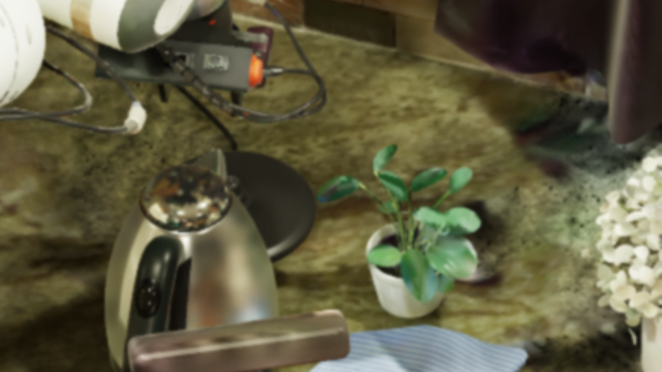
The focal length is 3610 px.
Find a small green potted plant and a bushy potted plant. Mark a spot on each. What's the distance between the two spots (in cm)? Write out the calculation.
Small green potted plant: at (392, 252), depth ≈ 331.6 cm
Bushy potted plant: at (652, 331), depth ≈ 323.1 cm
Offset in the image plane ≈ 23.6 cm
Depth offset = 331.6 - 323.1 = 8.5 cm
Total distance = √(offset in the image plane² + depth offset²) = √(23.6² + 8.5²) = 25.1 cm
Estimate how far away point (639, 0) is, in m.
3.299
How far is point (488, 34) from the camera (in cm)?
349.9
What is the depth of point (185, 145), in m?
3.547
